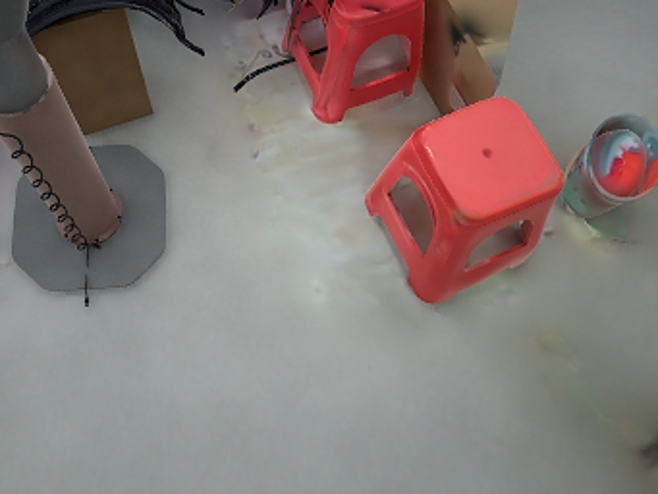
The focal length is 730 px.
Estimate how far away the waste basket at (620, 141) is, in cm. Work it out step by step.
Physical size ≈ 35.2 cm
Edge pixels: (571, 213), (656, 127)
Size in the image = √((656 − 571)² + (213 − 127)²) = 121 px
Distance = focal length × physical size / size in the image = 730 × 35.2 / 121 = 212.4 cm
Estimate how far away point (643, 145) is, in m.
2.15
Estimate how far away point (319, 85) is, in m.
2.37
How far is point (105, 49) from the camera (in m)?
2.07
